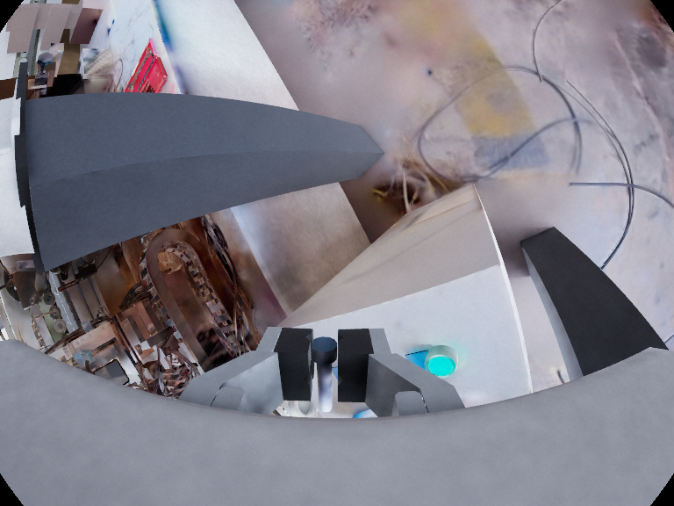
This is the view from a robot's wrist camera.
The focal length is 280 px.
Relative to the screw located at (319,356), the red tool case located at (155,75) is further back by 440 millimetres.
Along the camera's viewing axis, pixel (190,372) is 503 millimetres out.
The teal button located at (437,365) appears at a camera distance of 211 millimetres.
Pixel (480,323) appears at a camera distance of 196 millimetres.
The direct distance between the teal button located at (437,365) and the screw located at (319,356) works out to 171 millimetres.
